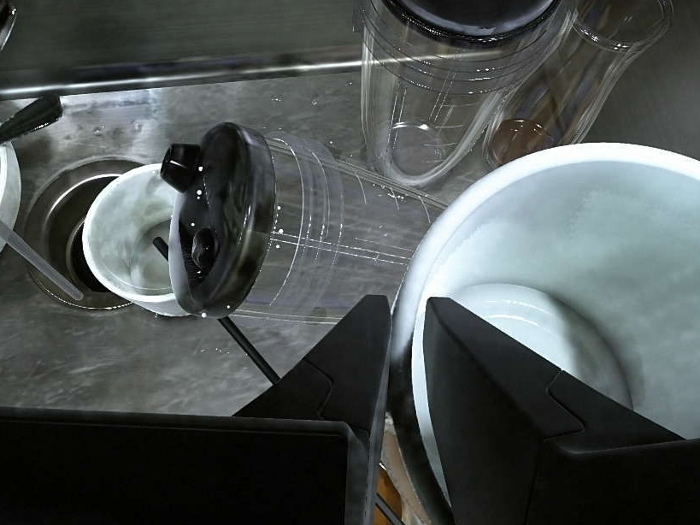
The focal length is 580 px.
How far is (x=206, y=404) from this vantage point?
37.5cm

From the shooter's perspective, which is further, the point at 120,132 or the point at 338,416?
the point at 120,132

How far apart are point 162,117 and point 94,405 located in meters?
0.214

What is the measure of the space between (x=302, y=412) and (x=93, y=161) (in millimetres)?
419

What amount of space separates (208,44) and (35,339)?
240 mm

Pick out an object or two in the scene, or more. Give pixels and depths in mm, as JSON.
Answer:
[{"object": "clear jar", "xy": [433, 122], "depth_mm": 320}, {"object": "metal spoon", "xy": [6, 14], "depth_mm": 334}]

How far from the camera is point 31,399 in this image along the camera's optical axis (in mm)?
365

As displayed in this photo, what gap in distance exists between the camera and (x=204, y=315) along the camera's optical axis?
263mm

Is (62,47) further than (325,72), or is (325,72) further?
(325,72)

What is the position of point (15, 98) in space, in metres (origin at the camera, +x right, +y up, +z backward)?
(-0.247, 0.121, -0.418)

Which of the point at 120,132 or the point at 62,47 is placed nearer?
the point at 62,47

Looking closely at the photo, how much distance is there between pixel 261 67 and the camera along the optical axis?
1.464 feet

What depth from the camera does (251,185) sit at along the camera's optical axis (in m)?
0.244

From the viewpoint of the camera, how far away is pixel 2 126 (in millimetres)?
343

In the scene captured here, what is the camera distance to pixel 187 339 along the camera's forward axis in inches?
15.35

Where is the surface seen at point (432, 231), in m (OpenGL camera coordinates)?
(0.014, 0.006, -0.104)

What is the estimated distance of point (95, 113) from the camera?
42.7cm

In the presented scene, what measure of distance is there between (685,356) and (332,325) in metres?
0.273
